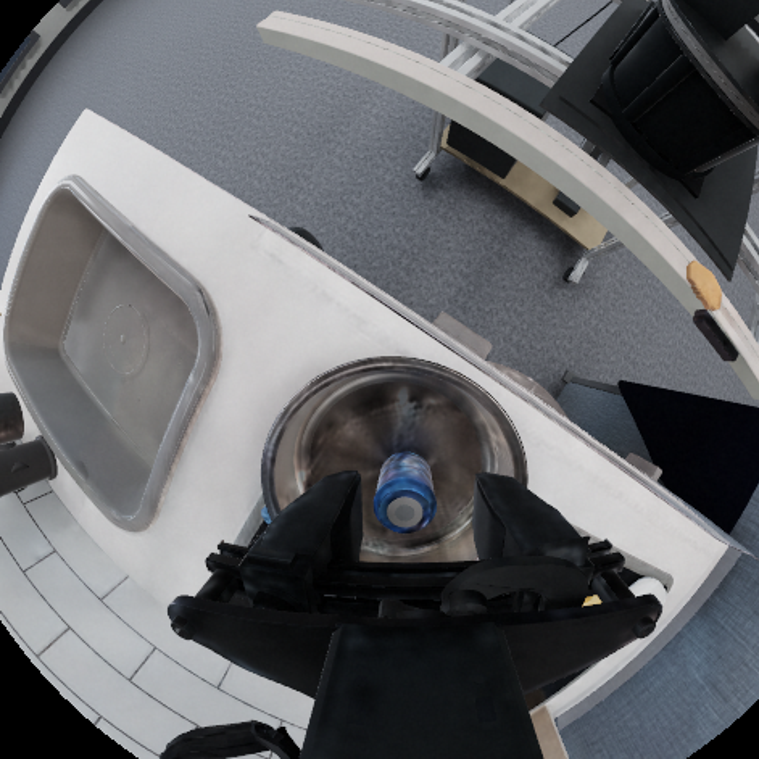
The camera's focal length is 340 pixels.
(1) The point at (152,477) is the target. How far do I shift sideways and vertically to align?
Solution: left: 6 inches, down: 1 inch
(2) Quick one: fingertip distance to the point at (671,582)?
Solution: 9 inches
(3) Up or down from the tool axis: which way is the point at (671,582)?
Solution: down
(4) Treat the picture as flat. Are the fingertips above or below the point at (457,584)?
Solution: above
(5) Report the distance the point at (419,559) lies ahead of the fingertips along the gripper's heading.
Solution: 1 inch
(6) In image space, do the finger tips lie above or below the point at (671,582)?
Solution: above
